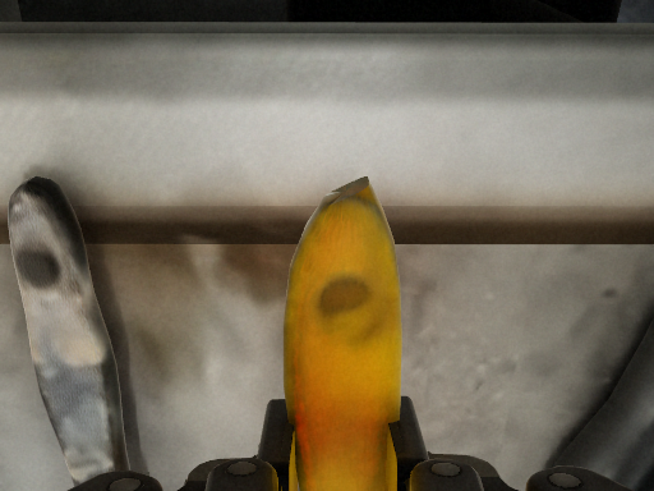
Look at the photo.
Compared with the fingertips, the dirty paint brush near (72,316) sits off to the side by 6.5 cm to the left.
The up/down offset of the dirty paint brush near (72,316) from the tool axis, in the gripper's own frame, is 2.8 cm up.
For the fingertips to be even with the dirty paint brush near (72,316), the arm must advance 0.7 cm.
